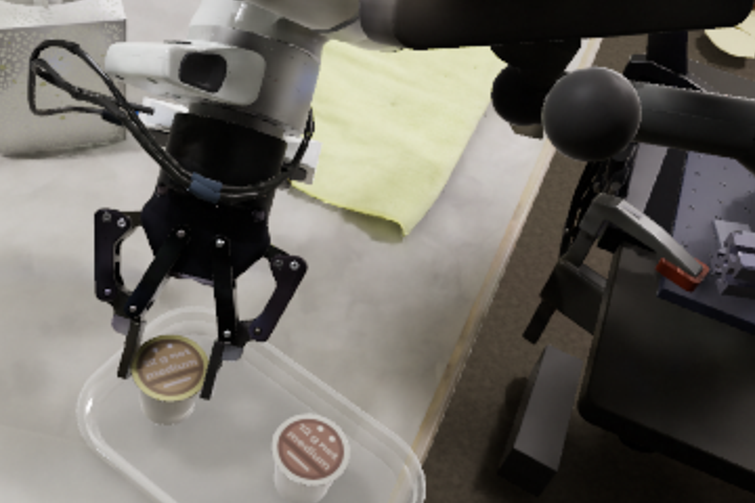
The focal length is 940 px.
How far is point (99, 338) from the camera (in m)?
0.69
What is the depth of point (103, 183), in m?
0.79
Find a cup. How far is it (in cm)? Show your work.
Location: (156, 365)
Edge pixels: (150, 419), (182, 335)
Apparent size = √((182 - 150)² + (419 - 335)²) = 90 px
Physical size ≈ 5.9 cm
Depth = focal length · physical size / apparent size = 940 · 5.9 / 90 = 61.6 cm
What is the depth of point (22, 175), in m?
0.78
